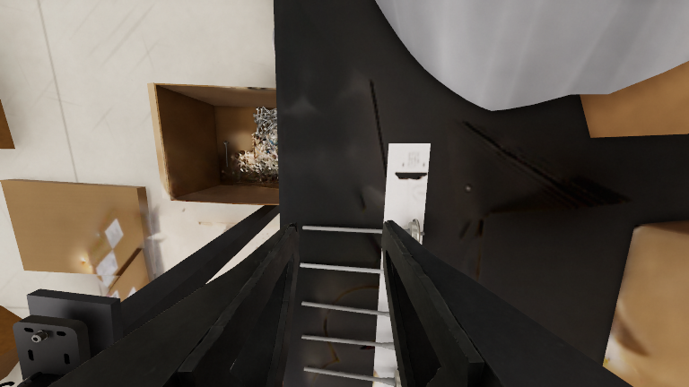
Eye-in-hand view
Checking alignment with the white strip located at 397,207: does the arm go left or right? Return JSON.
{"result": "right"}
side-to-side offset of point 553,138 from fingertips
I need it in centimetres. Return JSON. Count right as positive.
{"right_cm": 23.2}
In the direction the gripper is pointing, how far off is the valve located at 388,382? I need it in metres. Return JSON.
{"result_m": 0.011}
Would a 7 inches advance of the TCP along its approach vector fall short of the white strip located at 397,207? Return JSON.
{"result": false}
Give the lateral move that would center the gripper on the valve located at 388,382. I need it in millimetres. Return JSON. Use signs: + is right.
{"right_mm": 60}
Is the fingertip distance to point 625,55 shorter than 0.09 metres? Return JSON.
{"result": false}
